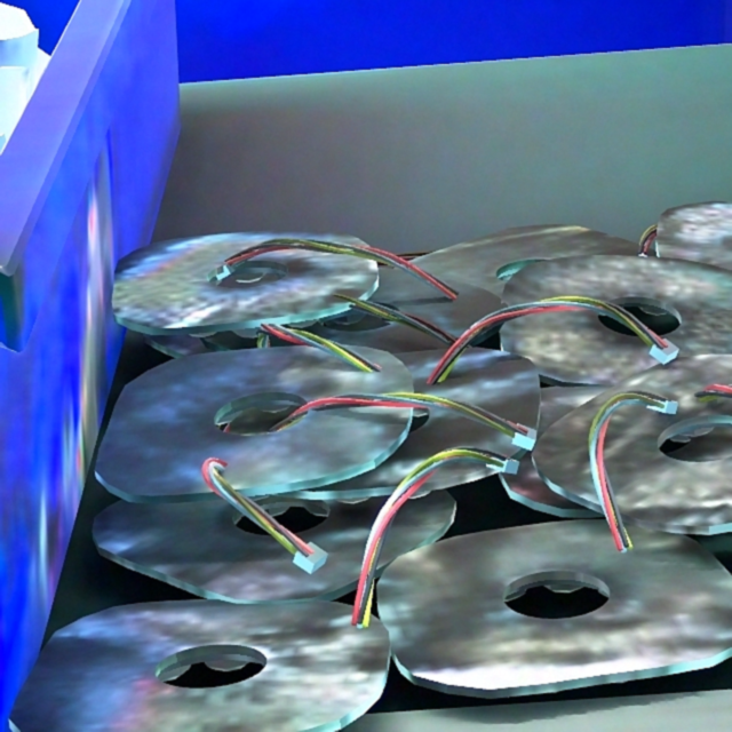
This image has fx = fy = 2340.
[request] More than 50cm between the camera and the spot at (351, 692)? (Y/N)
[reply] N
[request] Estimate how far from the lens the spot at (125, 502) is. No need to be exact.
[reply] roughly 43cm
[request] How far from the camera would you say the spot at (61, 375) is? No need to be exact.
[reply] roughly 42cm
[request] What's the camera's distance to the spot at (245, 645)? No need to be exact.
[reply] roughly 37cm
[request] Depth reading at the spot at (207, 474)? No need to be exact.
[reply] roughly 39cm
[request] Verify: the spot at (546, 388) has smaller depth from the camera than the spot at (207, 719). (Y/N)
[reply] N
